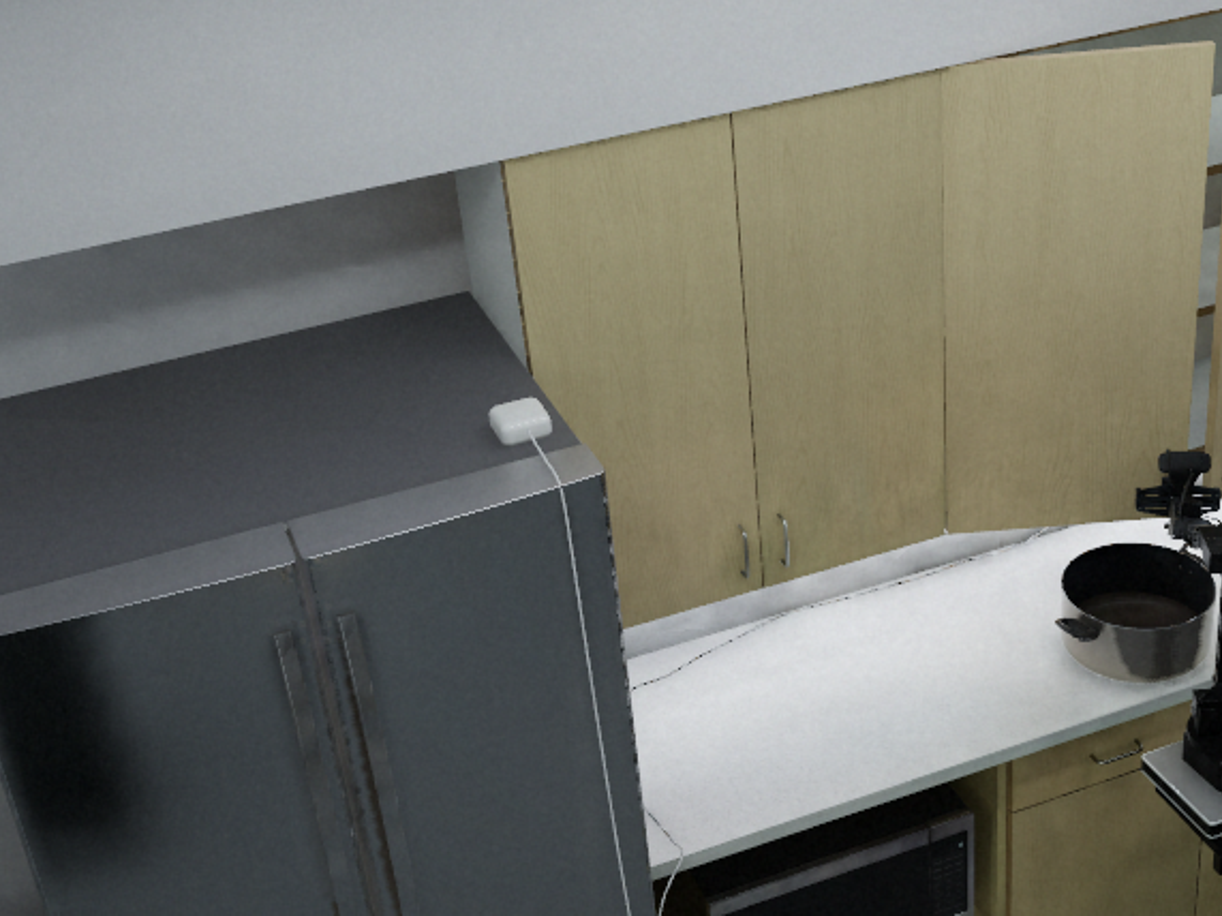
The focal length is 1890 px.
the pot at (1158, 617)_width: 0.29 m.
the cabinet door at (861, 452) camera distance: 3.41 m.
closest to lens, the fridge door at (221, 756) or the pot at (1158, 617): The fridge door.
